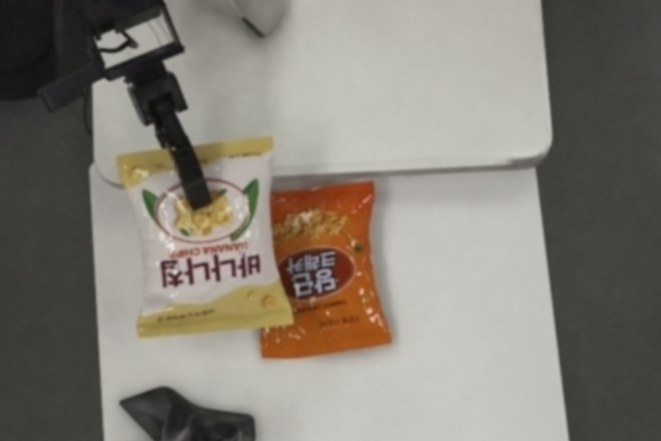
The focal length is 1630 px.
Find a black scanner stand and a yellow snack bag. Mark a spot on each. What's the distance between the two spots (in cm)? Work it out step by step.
Black scanner stand: pixel (203, 430), depth ≈ 193.6 cm
Yellow snack bag: pixel (230, 266), depth ≈ 196.3 cm
Difference across the image ≈ 19.8 cm
Depth difference = 196.3 - 193.6 = 2.7 cm
Total distance = sqrt(difference across the image^2 + depth difference^2) = sqrt(19.8^2 + 2.7^2) = 20.0 cm
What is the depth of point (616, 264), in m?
2.883
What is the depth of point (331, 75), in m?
2.154
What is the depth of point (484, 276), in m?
2.137
